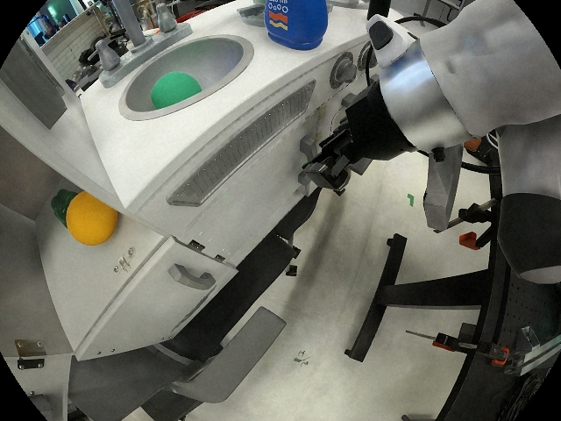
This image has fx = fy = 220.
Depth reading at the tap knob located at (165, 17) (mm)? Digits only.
185
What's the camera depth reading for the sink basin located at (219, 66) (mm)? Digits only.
238
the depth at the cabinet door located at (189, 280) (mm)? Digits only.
240
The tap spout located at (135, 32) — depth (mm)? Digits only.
172
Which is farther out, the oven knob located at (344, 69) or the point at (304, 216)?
point at (304, 216)
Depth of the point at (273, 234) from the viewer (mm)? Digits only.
594
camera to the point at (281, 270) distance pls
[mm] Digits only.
523
